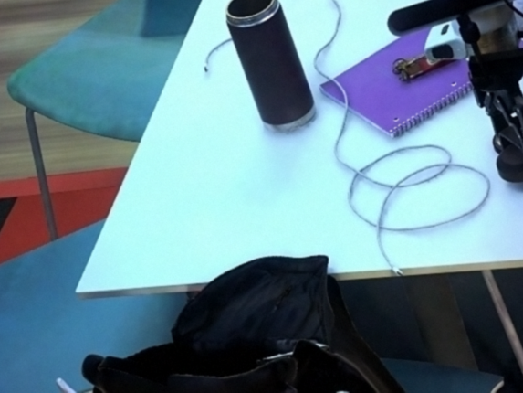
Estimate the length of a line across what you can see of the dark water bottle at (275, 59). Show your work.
Real span ≈ 8.6 cm
Opposite edges: (243, 71), (297, 52)
Apparent span = √((297 − 243)² + (71 − 52)²) = 57 px
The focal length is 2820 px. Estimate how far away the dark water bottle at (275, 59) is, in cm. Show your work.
Distance from the camera = focal length × real span / apparent span = 2820 × 8.6 / 57 = 425.5 cm
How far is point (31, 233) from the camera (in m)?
5.624
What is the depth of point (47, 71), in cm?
512.2
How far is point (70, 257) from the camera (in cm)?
463.9
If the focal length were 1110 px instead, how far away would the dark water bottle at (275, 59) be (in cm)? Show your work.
Distance from the camera = focal length × real span / apparent span = 1110 × 8.6 / 57 = 167.5 cm
